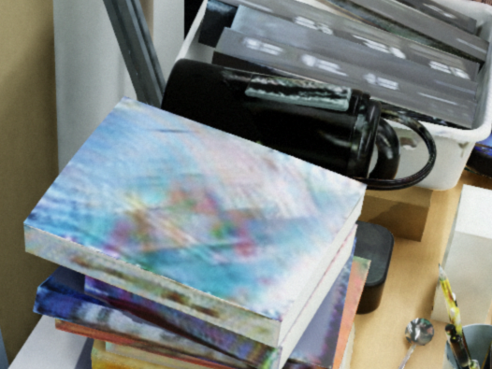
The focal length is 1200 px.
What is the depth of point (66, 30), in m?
2.026
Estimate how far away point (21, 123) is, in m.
1.752
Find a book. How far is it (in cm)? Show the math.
Location: (215, 241)
Edges: (64, 167), (326, 268)
Size in pixels = sqrt((326 - 64)^2 + (268 - 167)^2) = 281 px
Physical size ≈ 22.7 cm
Distance = focal length * physical size / size in pixels = 1200 * 22.7 / 281 = 96.9 cm
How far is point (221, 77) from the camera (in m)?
1.102
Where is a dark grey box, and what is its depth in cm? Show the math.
Location: (267, 21)
Edges: (234, 16), (476, 95)
Size in pixels = sqrt((476 - 234)^2 + (95 - 16)^2) = 255 px
Physical size ≈ 26.7 cm
Distance = focal length * physical size / size in pixels = 1200 * 26.7 / 255 = 125.6 cm
